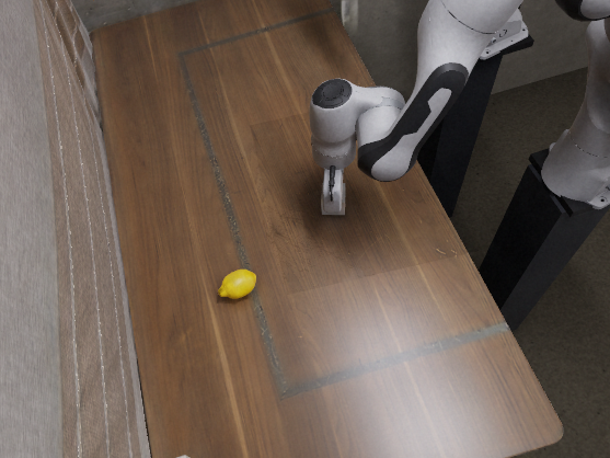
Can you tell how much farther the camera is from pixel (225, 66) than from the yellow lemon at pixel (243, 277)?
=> 39.9 centimeters
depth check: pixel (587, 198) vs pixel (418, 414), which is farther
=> pixel (587, 198)
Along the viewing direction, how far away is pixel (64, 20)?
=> 139.4 centimeters
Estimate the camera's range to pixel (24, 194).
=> 76.4 centimeters
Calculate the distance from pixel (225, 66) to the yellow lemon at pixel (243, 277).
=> 70.4 centimeters
